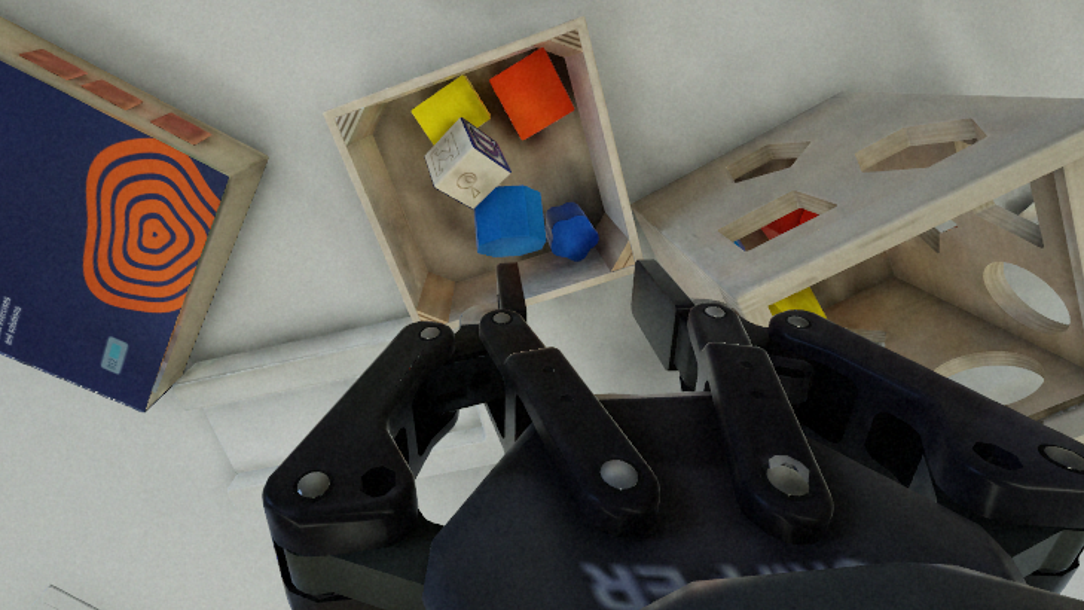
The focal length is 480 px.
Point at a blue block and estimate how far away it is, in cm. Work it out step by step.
Position in the image: (515, 222)
Edges: (474, 223), (543, 218)
Size in the image = √((543 - 474)² + (223 - 218)²) = 69 px
True size ≈ 3.8 cm
Depth = focal length · true size / size in the image = 480 · 3.8 / 69 = 26.4 cm
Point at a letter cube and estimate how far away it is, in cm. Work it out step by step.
Position in the image: (458, 174)
Edges: (440, 139), (492, 191)
Size in the image = √((492 - 440)² + (191 - 139)²) = 74 px
True size ≈ 3.9 cm
Depth = focal length · true size / size in the image = 480 · 3.9 / 74 = 25.3 cm
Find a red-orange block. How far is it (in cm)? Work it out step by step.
Position in the image: (525, 101)
Edges: (516, 63), (549, 124)
Size in the image = √((549 - 516)² + (124 - 63)²) = 69 px
True size ≈ 3.8 cm
Depth = focal length · true size / size in the image = 480 · 3.8 / 69 = 26.4 cm
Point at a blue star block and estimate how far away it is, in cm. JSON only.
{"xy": [562, 235], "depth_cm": 27.9}
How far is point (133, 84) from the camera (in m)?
0.286
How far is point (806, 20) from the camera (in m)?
0.274
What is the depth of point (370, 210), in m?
0.248
